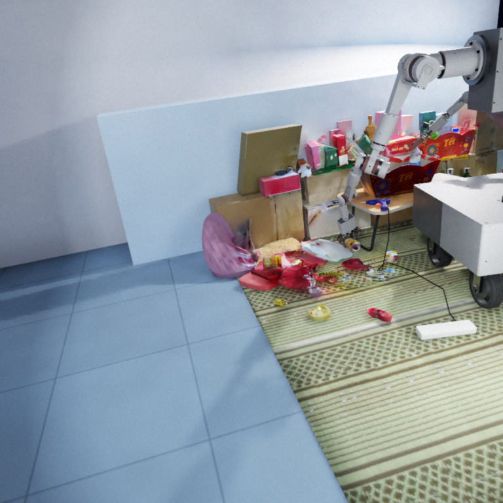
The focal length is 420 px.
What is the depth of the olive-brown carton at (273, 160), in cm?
233.6
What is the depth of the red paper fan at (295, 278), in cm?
203.8
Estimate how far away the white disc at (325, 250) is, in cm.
221.3
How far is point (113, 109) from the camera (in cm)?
251.5
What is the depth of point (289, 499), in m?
1.02
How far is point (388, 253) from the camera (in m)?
2.09
